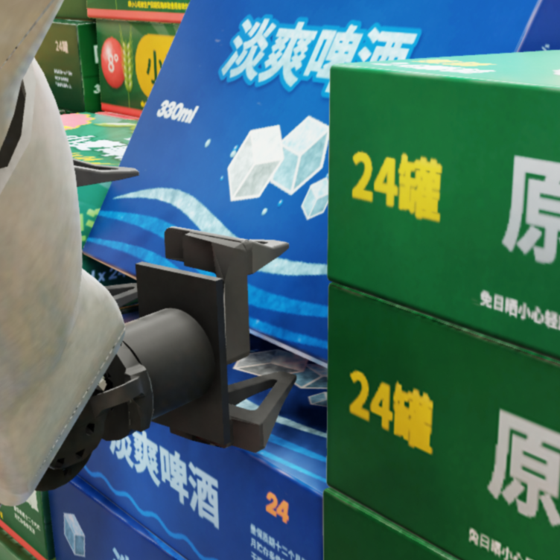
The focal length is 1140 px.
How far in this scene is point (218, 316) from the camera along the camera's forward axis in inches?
25.62

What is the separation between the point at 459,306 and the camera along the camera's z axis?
0.559m

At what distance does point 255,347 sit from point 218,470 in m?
0.185

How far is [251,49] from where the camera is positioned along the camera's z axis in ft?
3.029

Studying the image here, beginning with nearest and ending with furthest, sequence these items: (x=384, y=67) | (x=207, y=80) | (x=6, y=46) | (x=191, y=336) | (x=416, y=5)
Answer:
(x=6, y=46) → (x=384, y=67) → (x=191, y=336) → (x=416, y=5) → (x=207, y=80)

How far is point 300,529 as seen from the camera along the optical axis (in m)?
0.710

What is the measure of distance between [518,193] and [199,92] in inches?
19.20

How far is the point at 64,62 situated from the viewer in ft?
4.780

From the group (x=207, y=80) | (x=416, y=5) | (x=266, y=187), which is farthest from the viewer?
(x=207, y=80)

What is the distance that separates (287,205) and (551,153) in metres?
0.337

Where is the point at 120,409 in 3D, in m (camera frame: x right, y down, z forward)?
(-0.088, 0.071, 0.622)

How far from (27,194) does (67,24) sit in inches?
46.45

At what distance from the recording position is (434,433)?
591mm

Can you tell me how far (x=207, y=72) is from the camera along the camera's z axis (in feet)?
3.148

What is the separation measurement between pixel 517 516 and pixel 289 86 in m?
0.426

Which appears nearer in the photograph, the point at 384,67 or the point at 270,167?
the point at 384,67

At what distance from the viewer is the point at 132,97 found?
1.362 meters

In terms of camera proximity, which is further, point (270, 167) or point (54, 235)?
point (270, 167)

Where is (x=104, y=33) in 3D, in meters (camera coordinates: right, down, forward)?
(-0.212, -0.297, 1.391)

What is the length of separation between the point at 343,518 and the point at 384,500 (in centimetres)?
4.2

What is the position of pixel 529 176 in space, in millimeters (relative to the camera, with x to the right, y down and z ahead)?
(111, -46, 510)

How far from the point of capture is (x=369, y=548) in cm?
65.0

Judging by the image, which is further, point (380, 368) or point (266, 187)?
point (266, 187)
